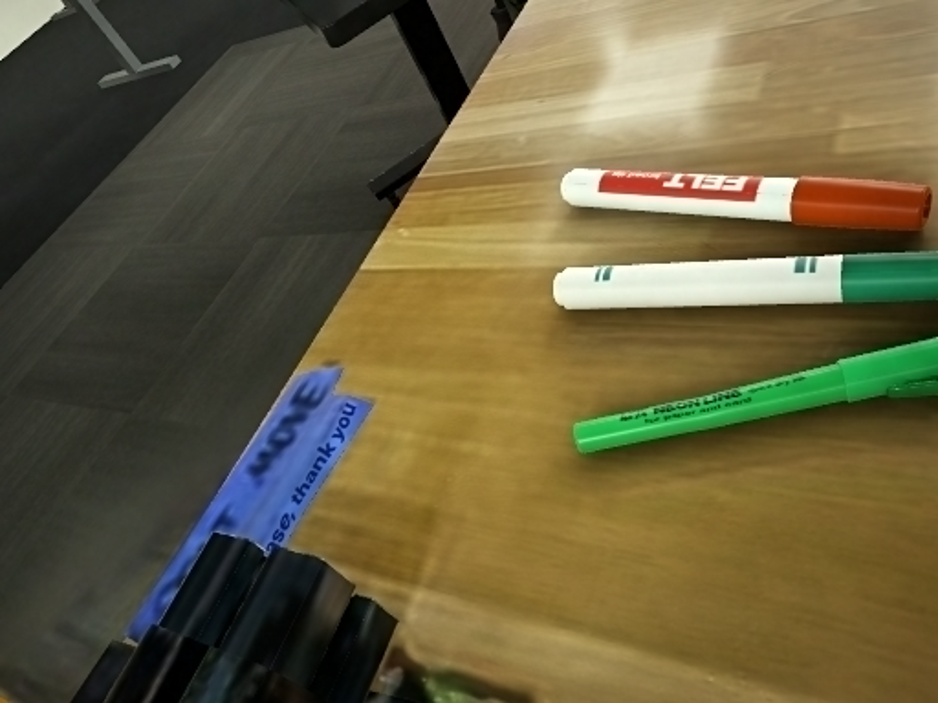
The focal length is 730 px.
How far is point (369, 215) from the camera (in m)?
1.911
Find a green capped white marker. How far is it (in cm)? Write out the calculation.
Location: (642, 290)
Opposite edges: (553, 292), (840, 278)
Size in pixels = √((840 - 553)² + (292 - 278)²) = 287 px
Actual size ≈ 9.0 cm
Depth = focal length · actual size / size in pixels = 730 · 9.0 / 287 = 22.9 cm
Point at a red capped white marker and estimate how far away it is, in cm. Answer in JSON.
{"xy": [731, 196], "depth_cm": 25.3}
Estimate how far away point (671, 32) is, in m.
0.365
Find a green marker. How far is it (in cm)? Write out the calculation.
Location: (691, 410)
Opposite edges: (575, 438), (844, 381)
Size in pixels = √((844 - 575)² + (438 - 381)²) = 275 px
Actual size ≈ 7.4 cm
Depth = focal length · actual size / size in pixels = 730 · 7.4 / 275 = 19.6 cm
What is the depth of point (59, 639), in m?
1.381
